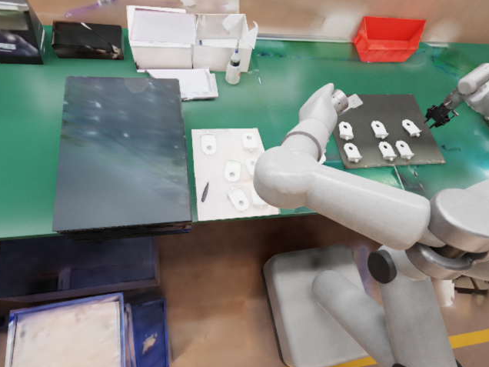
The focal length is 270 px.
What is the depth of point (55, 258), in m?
1.233
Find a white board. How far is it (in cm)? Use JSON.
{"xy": [212, 167], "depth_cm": 98.6}
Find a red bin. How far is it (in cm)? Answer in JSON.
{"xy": [370, 41], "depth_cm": 137.1}
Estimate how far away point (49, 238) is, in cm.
125.9
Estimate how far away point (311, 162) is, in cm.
48.7
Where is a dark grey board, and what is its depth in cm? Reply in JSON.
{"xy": [430, 153], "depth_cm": 116.0}
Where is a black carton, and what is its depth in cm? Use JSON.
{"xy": [11, 22], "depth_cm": 89.2}
